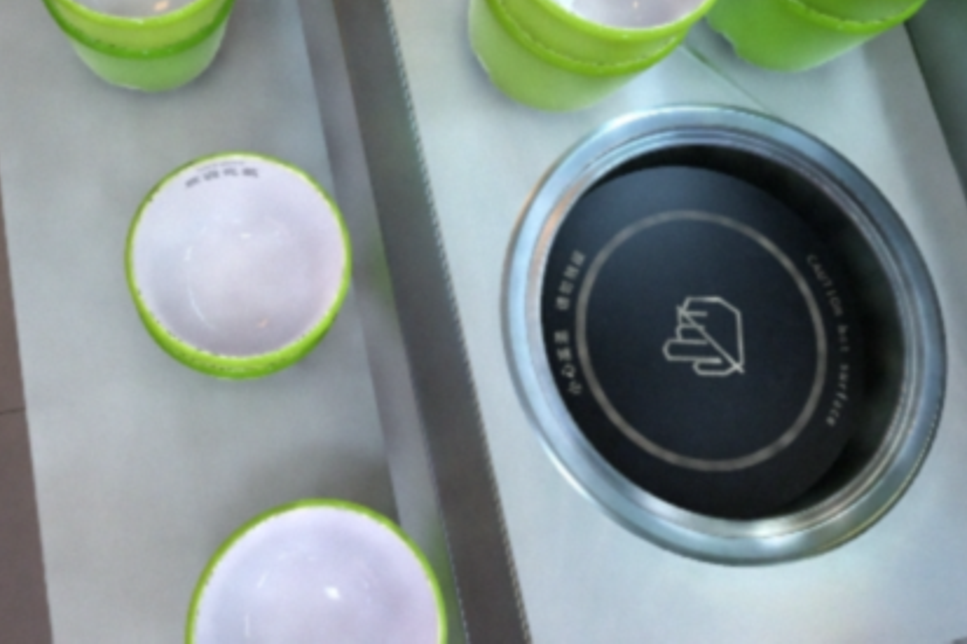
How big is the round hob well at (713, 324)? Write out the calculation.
Actual span ≈ 24.4 cm
Opposite edges: (552, 163), (894, 505)
Span in the image = √((894 - 552)² + (505 - 163)²) = 484 px
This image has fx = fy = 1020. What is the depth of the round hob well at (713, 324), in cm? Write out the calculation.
Distance from the camera = focal length · actual span / span in the image = 1020 · 24.4 / 484 = 51.4 cm
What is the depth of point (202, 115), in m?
0.633
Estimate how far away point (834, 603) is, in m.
0.498
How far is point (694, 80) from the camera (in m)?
0.564
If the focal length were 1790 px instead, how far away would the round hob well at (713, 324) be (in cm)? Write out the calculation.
Distance from the camera = focal length · actual span / span in the image = 1790 · 24.4 / 484 = 90.2 cm
